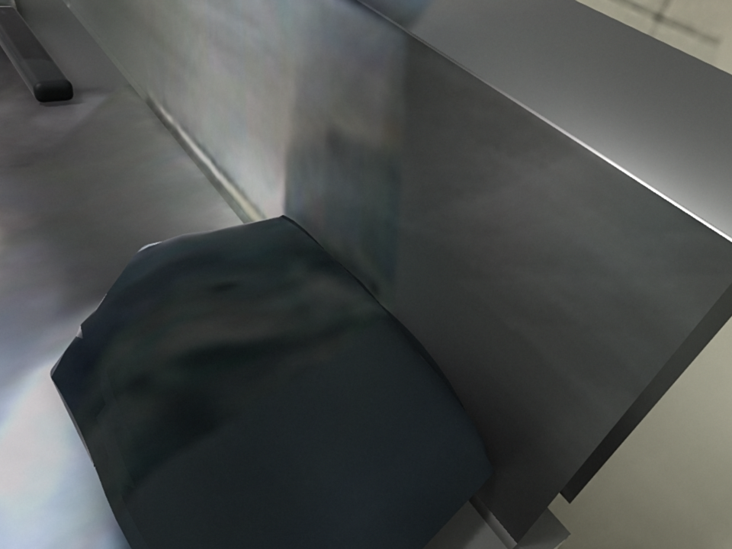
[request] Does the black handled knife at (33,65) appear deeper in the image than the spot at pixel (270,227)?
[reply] yes
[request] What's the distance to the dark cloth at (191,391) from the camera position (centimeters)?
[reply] 16.0
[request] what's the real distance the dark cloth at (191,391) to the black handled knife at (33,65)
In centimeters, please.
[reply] 26.6
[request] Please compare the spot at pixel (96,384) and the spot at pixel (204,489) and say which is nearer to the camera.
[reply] spot at pixel (204,489)
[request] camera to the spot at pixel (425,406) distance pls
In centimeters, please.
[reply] 17.7
